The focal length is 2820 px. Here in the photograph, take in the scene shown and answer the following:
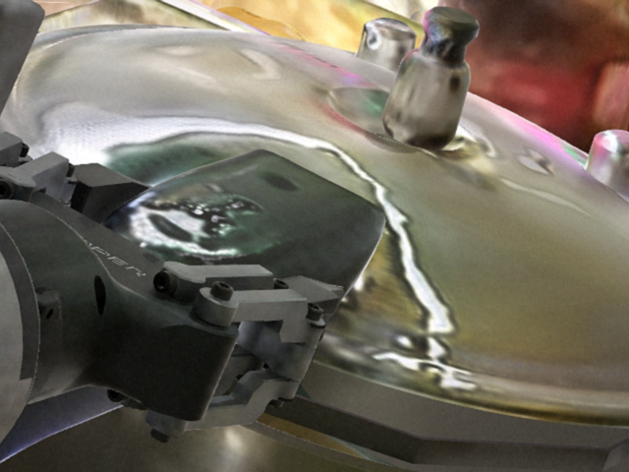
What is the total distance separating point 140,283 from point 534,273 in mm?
193

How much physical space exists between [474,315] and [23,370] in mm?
236

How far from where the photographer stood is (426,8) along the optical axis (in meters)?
1.555

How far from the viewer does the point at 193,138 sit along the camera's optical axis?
33.70 inches

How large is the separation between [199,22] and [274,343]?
627mm

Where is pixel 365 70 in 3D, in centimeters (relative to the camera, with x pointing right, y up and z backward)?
(1.7, 5.6, -95.3)

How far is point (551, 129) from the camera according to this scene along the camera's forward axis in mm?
1303

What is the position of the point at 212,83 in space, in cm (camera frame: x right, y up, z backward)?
(-3.2, 4.9, -89.6)

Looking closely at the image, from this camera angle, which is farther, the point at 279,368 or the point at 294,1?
the point at 294,1

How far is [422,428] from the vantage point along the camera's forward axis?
106.3cm

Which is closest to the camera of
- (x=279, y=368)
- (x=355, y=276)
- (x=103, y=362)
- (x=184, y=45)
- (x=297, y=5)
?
(x=103, y=362)

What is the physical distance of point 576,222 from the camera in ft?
2.912

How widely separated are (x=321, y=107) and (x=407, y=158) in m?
0.036

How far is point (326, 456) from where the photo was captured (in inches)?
31.84

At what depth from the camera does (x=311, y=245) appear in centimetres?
77.9

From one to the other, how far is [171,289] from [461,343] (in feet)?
0.482

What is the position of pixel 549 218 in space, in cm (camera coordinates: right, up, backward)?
(7.4, 0.5, -88.0)

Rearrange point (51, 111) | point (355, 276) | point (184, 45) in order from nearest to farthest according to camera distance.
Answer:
point (355, 276)
point (51, 111)
point (184, 45)

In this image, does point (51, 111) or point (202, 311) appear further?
point (51, 111)

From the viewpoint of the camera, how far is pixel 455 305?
816 mm

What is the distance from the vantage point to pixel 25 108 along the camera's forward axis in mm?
873

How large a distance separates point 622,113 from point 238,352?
2.040ft

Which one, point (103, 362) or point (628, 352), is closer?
point (103, 362)
